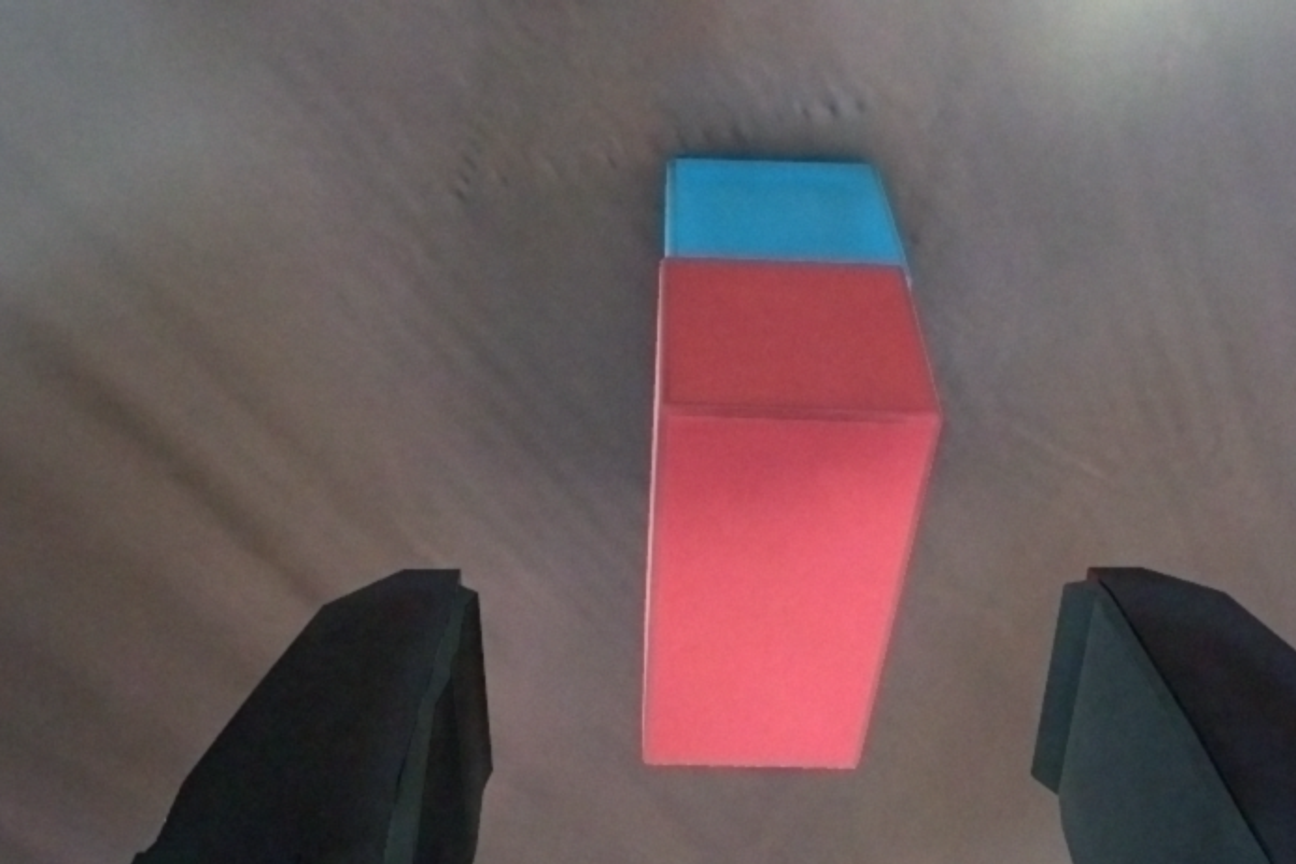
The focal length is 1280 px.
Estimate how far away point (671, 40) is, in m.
0.16
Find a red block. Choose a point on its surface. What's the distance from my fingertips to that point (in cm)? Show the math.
Where the fingertips would meet: at (768, 669), depth ≈ 11.5 cm
Red block: at (757, 657), depth ≈ 15.3 cm
Ahead = object depth − fingertip depth = 15.3 − 11.5 = 3.8 cm
Right of the fingertips ≈ 0.2 cm
Down from the fingertips ≈ 0.3 cm
Total distance = √(ahead² + right² + down²) = √(3.8² + 0.2² + 0.3²) = 3.8 cm
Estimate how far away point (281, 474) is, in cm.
20.7
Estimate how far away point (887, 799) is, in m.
0.27
